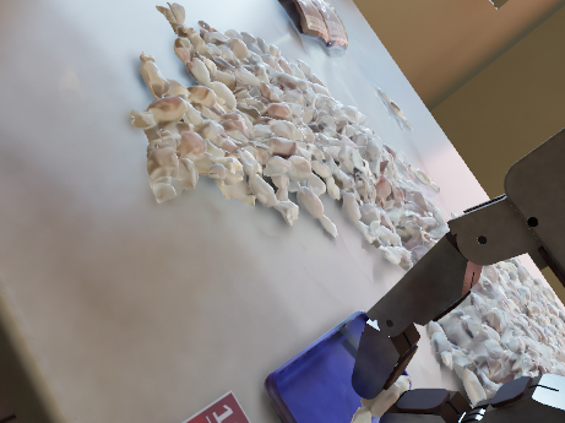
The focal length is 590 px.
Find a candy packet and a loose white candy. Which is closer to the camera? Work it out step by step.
Candy packet: at (297, 9), depth: about 82.1 cm
Loose white candy: at (222, 91), depth: about 52.4 cm
Depths: 52.4 < 82.1
Closer: loose white candy
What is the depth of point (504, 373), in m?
0.598
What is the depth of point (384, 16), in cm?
165.9
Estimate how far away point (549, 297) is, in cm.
89.6
